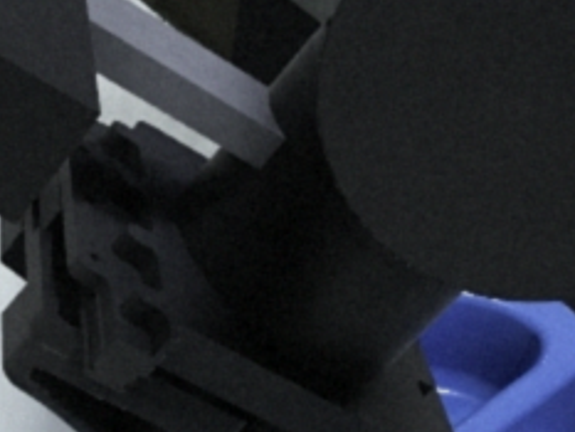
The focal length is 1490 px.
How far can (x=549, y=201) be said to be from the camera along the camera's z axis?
206 mm

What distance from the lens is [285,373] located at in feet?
0.934

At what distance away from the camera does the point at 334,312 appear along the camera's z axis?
0.944 ft

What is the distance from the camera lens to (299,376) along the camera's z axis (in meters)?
0.288

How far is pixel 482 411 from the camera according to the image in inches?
20.20

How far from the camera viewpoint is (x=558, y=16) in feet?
0.651

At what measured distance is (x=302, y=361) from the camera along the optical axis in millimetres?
293

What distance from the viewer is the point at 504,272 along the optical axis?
210 mm
